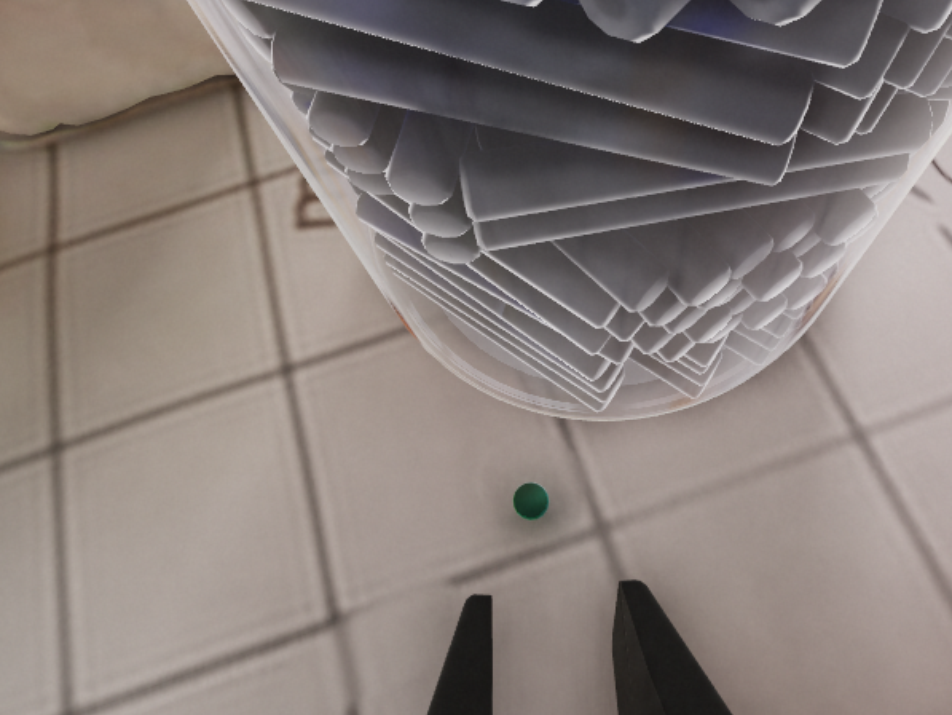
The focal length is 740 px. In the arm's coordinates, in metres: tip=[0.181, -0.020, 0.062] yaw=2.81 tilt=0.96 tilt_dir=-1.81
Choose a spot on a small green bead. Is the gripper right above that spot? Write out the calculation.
Small green bead: pixel (523, 497)
Spot straight below the gripper: (561, 616)
Error right in the image ~ -0.005 m
Error up in the image ~ 0.018 m
Image right, in the arm's axes = (cos(yaw), sin(yaw)) = (cos(2.81), sin(2.81)) = (-0.946, 0.326)
Image up, in the arm's axes = (-sin(yaw), cos(yaw)) = (-0.326, -0.946)
Move = error right * image right + error up * image up = -0.005 * (-0.946, 0.326) + 0.018 * (-0.326, -0.946) = (-0.001, -0.019) m
Target = tip + move = (0.181, -0.020) + (-0.001, -0.019) = (0.180, -0.039) m
Distance to move = sqrt((-0.001)**2 + (-0.019)**2) = 0.019 m
Lined up (within 0.02 m)? 0.019 < 0.02, so yes
